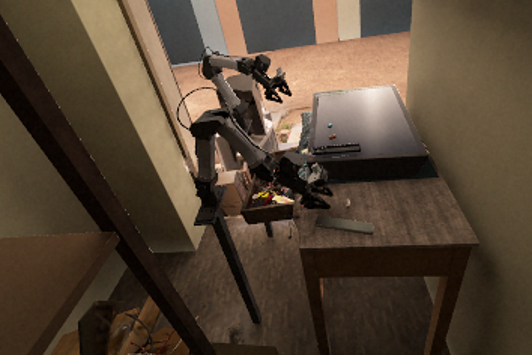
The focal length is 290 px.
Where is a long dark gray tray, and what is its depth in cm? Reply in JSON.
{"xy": [352, 149], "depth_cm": 119.8}
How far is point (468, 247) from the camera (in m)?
0.916
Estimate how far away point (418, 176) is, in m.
1.164
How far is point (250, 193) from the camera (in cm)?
141.8
